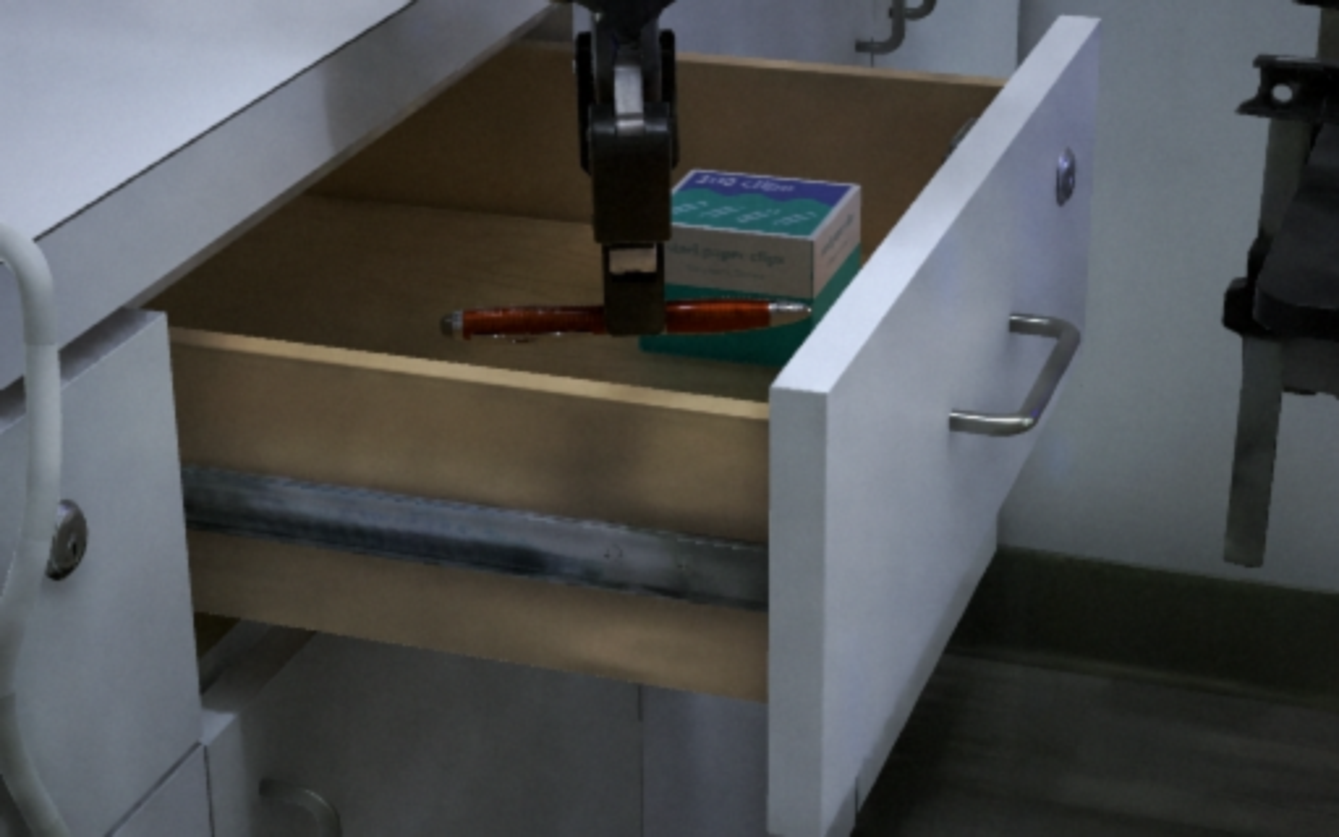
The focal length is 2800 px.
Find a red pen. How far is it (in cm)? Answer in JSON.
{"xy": [555, 328], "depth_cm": 101.7}
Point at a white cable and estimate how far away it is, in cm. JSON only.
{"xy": [30, 545], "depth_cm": 78.5}
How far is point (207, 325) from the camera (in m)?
1.182
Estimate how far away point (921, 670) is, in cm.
210.6
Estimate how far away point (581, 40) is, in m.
0.993
